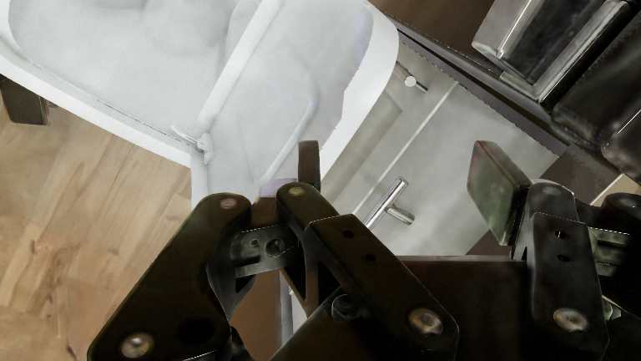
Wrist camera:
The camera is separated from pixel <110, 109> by 52.5 centimeters.
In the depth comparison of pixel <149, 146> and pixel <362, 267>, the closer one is pixel <362, 267>.
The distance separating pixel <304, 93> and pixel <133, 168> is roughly 92.8 centimeters.
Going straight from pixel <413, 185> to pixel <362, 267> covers 30.7 centimeters.
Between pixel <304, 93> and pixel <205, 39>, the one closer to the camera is pixel <304, 93>.
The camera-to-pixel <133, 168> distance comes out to 116.6 centimeters.
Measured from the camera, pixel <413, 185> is 38.3 centimeters away.
